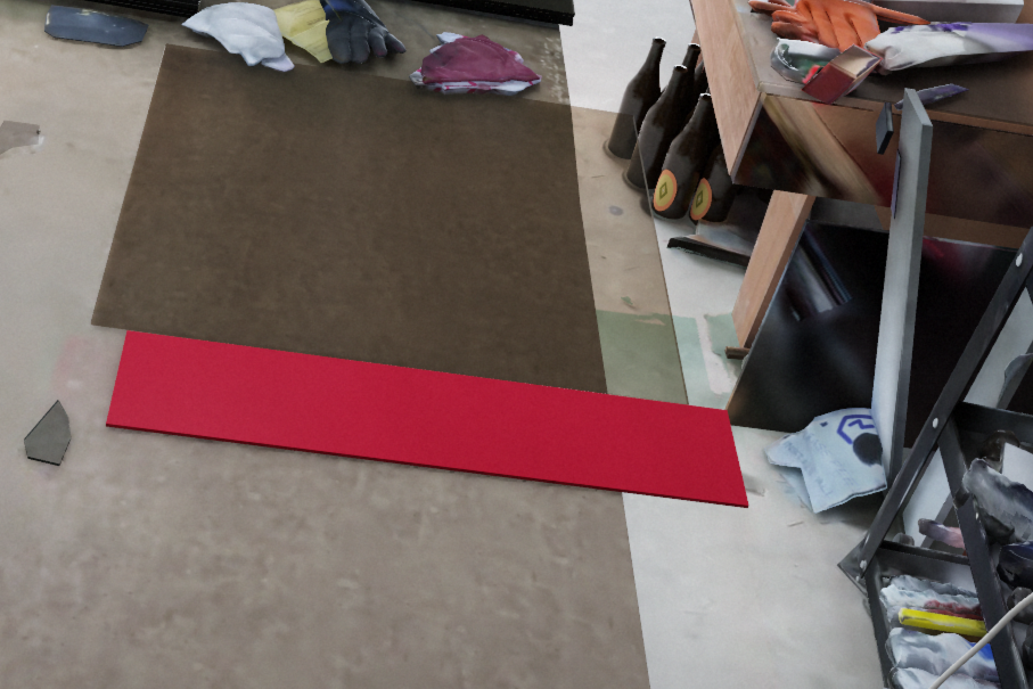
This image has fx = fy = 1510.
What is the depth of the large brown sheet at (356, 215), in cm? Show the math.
Real size ≈ 59.0 cm
Edges: (127, 184), (661, 258)
Size in the image = √((661 − 127)² + (258 − 184)²) = 539 px
Distance = focal length × real size ÷ size in the image = 1510 × 59.0 ÷ 539 = 165.3 cm
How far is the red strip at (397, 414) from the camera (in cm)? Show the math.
Real size ≈ 59.3 cm
Edges: (116, 378), (737, 459)
Size in the image = √((737 − 116)² + (459 − 378)²) = 626 px
Distance = focal length × real size ÷ size in the image = 1510 × 59.3 ÷ 626 = 143.0 cm
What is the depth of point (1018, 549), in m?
1.94
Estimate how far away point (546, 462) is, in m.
1.40
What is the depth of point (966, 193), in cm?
234.6
